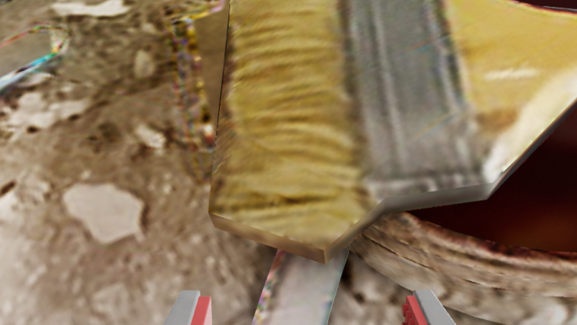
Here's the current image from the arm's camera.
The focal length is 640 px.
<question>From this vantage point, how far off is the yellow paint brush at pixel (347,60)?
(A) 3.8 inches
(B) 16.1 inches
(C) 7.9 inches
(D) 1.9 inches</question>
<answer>(C) 7.9 inches</answer>
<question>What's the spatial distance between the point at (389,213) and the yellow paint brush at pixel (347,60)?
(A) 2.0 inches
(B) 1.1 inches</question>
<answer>(A) 2.0 inches</answer>
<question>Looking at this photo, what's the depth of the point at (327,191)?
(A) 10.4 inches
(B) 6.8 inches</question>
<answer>(B) 6.8 inches</answer>
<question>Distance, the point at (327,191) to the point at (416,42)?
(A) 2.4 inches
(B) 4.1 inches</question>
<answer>(A) 2.4 inches</answer>
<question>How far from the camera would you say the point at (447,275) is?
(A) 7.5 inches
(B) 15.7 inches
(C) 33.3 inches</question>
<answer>(A) 7.5 inches</answer>
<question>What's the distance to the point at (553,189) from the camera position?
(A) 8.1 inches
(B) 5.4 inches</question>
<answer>(A) 8.1 inches</answer>
